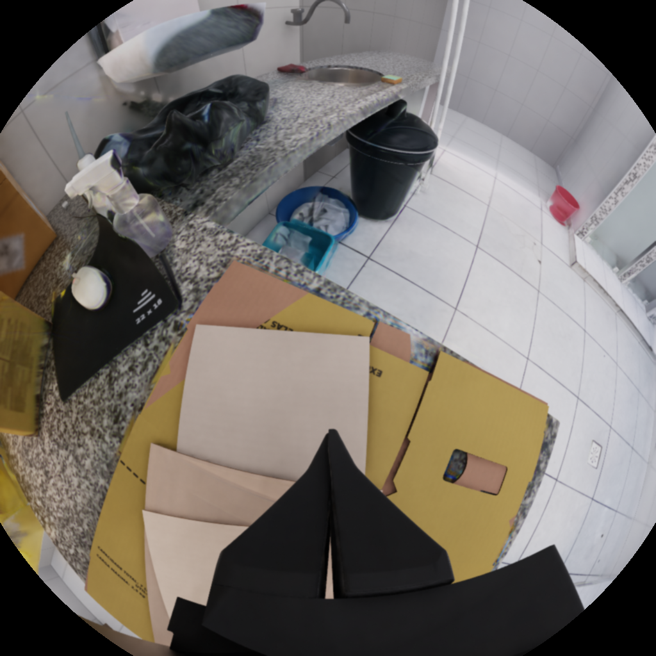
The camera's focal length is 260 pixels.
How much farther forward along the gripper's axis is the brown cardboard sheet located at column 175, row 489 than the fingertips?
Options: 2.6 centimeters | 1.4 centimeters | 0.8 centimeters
2.6 centimeters
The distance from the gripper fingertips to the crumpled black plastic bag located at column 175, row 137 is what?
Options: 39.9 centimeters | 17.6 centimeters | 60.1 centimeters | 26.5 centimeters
39.9 centimeters
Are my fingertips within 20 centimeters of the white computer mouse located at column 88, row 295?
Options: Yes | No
No
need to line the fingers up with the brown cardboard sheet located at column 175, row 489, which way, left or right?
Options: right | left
left
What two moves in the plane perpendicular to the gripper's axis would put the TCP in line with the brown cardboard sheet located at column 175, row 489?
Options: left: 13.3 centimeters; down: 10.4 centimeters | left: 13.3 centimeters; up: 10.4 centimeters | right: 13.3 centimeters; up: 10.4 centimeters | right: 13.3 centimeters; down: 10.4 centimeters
left: 13.3 centimeters; down: 10.4 centimeters
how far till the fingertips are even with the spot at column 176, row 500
1.9 centimeters
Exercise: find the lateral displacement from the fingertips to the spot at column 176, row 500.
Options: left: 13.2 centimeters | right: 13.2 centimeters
left: 13.2 centimeters
